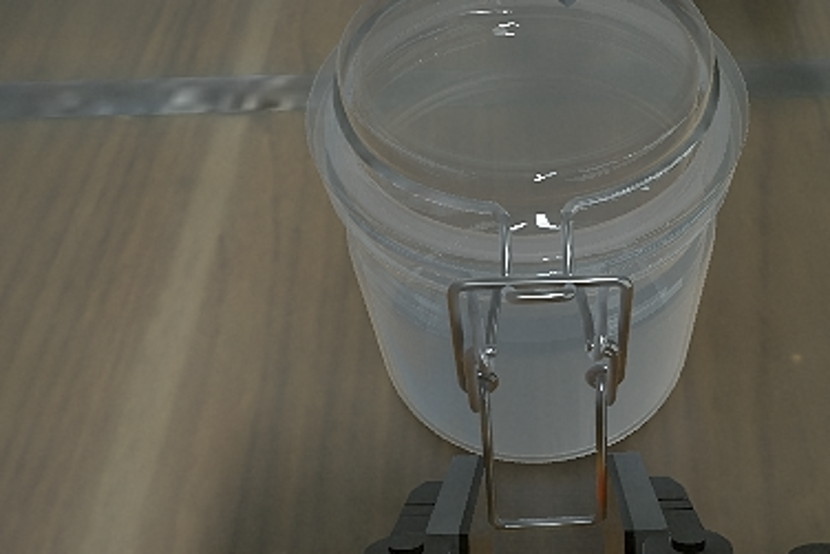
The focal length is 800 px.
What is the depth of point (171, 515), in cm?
18.6
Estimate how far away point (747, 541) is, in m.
0.18
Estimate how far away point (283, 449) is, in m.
0.20
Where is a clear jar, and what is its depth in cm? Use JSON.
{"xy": [438, 107], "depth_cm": 13.1}
